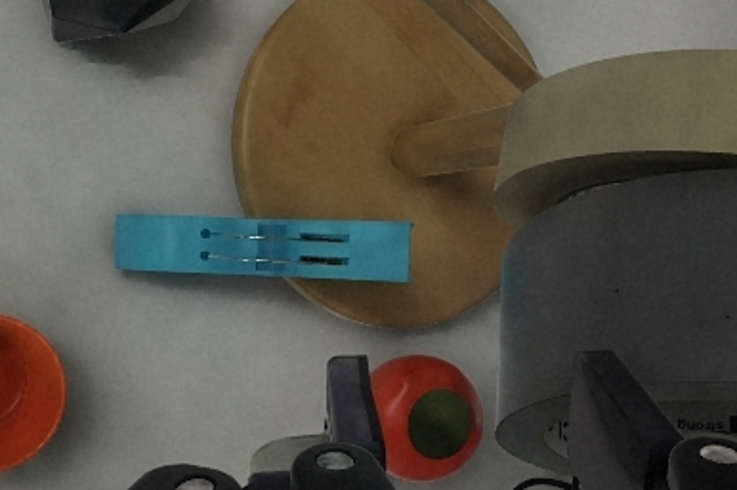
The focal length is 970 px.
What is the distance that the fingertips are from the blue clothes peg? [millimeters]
~220 millimetres
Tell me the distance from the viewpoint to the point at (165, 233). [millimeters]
~379 millimetres
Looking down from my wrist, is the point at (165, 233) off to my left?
yes
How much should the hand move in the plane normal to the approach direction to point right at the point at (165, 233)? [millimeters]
left 83 millimetres; down 27 millimetres
